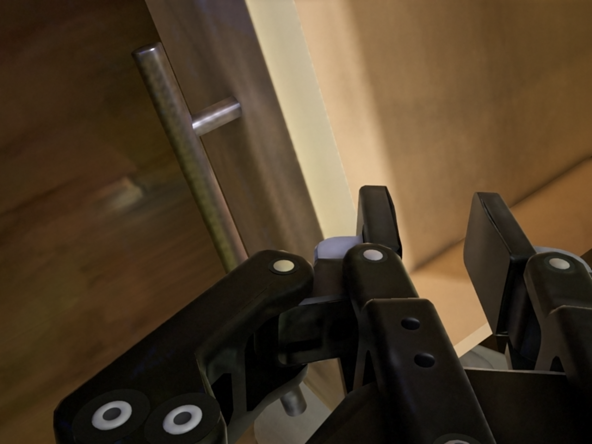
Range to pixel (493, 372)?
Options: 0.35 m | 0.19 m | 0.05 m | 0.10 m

0.10 m

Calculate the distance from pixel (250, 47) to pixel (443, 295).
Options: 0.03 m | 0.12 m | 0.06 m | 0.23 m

0.23 m

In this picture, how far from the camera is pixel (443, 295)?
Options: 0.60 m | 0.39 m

0.39 m

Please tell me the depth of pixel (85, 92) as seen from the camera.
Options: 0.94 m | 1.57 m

0.94 m

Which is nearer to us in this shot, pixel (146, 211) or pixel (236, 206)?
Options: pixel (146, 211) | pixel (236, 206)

pixel (236, 206)

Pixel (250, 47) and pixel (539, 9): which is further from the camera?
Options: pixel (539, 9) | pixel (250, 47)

pixel (539, 9)

